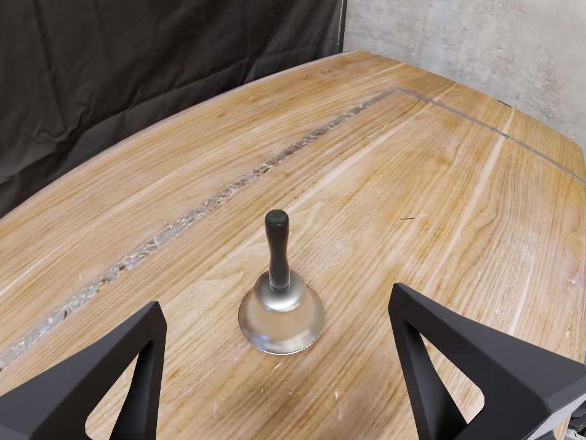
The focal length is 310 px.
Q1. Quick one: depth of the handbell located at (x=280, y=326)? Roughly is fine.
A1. ~23 cm

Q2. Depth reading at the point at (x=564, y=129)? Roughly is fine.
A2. ~56 cm

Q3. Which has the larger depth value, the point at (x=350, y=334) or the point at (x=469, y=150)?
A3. the point at (x=469, y=150)

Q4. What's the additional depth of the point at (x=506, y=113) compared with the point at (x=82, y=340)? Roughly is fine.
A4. ~37 cm

